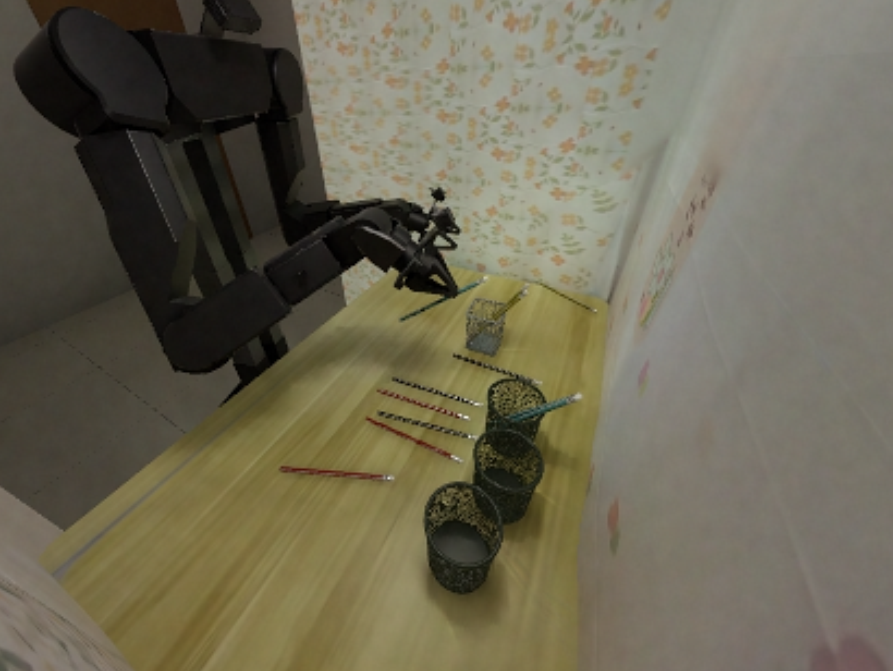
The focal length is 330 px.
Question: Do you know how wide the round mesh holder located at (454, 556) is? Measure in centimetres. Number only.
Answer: 8.2

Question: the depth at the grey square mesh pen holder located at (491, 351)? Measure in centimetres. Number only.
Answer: 71.1

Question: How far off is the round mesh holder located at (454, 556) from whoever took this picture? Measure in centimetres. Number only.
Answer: 41.9

